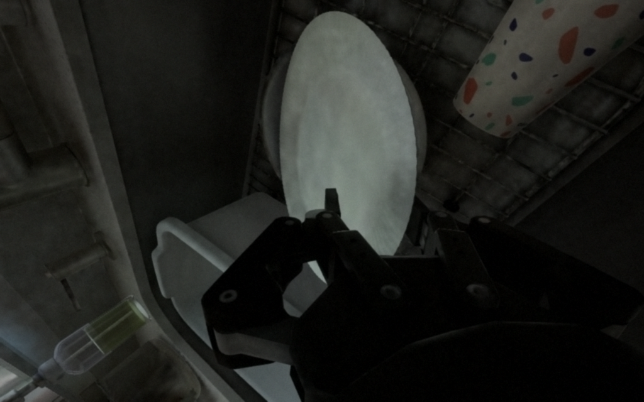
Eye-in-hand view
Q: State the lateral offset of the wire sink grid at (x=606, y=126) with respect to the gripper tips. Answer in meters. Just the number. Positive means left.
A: -0.212
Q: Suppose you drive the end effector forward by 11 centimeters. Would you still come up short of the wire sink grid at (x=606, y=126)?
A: no
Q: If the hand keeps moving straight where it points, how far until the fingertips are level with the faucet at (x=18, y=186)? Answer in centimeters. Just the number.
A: 9.0
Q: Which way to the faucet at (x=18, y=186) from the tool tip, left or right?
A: left
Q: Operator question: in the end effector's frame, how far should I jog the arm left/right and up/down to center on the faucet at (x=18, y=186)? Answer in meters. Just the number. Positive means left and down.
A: (0.326, 0.019)
